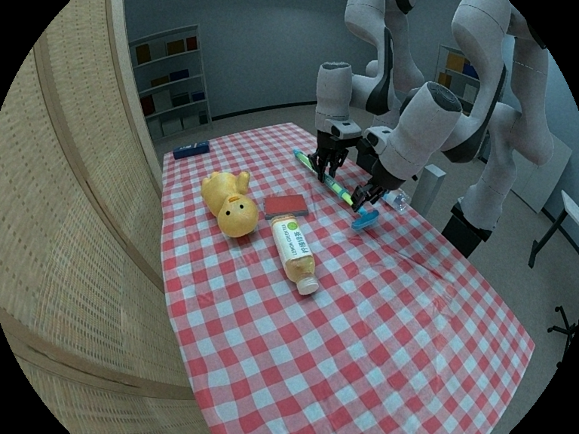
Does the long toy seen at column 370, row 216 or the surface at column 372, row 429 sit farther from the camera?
The long toy seen at column 370, row 216
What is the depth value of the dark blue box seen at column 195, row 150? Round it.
Roughly 84 cm
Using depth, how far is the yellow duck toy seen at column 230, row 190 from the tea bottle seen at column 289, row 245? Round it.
Roughly 20 cm
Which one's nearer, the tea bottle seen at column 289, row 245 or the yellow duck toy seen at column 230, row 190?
The tea bottle
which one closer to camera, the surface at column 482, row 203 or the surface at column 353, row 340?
The surface at column 353, row 340
